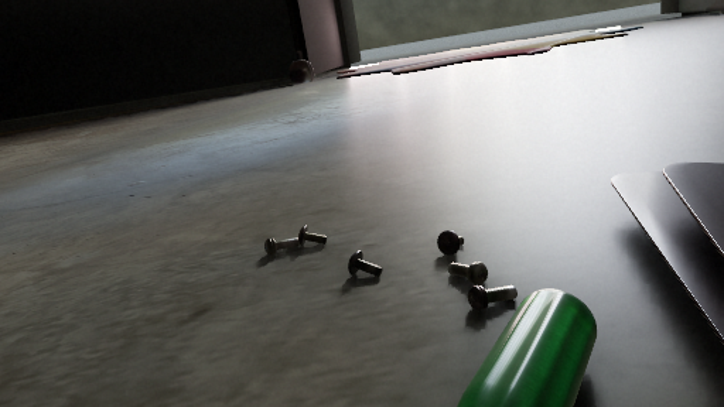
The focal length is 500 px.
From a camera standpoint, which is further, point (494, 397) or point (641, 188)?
point (641, 188)

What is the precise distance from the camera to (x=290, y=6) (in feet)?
5.18

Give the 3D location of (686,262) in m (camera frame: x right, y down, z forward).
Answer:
(0.094, 0.017, 0.146)

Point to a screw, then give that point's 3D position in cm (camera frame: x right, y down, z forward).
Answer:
(489, 296), at (4.2, 3.0, 16.4)

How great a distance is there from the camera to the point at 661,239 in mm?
161

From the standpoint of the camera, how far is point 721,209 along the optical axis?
0.477 ft

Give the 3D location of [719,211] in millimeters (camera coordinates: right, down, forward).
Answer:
(103, 2, 145)

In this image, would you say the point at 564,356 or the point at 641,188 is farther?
the point at 641,188

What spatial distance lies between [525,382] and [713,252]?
9.1 centimetres

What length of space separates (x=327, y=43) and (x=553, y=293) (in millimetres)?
1884

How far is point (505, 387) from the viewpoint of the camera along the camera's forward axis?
0.10 metres

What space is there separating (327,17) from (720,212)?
1943mm

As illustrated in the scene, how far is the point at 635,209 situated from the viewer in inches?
7.28

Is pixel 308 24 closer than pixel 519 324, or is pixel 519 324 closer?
pixel 519 324

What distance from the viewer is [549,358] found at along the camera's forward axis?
10.7 centimetres

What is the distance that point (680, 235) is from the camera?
162mm

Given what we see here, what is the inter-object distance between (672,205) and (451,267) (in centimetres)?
8.4

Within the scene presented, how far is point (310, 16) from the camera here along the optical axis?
1706mm
